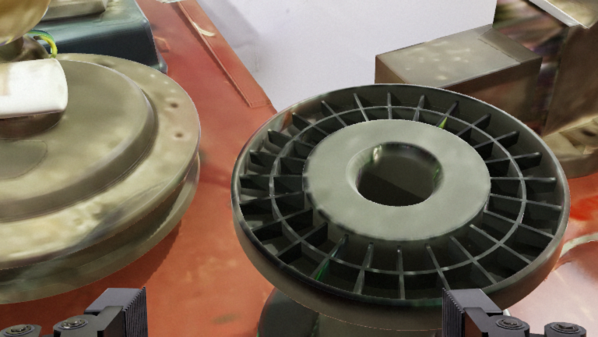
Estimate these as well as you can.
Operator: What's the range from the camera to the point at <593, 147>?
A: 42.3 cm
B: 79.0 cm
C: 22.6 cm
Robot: A
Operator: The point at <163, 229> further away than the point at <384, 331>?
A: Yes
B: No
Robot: A
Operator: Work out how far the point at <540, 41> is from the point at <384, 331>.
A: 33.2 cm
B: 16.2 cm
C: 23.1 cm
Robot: C
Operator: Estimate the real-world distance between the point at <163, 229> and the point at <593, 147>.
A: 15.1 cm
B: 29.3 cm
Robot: B
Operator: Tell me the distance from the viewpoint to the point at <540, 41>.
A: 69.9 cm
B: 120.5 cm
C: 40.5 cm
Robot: C
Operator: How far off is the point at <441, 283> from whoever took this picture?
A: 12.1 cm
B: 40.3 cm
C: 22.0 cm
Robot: C
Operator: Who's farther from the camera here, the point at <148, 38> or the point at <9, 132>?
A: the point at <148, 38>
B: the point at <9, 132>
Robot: A
